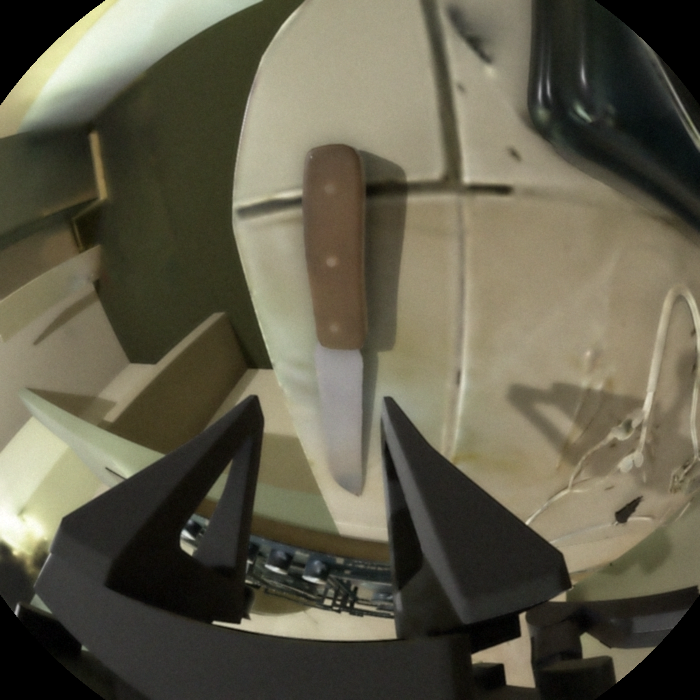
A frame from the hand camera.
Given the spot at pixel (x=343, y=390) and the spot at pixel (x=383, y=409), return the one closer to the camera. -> The spot at pixel (x=383, y=409) is closer.
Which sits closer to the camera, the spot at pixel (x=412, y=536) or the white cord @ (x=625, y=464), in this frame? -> The spot at pixel (x=412, y=536), by the look of it.
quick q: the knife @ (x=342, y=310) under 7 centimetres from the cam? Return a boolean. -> False
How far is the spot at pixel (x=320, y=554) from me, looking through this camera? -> The camera is 34.1 centimetres from the spot at pixel (x=320, y=554).
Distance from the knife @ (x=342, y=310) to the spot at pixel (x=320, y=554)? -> My estimate is 35.7 centimetres.
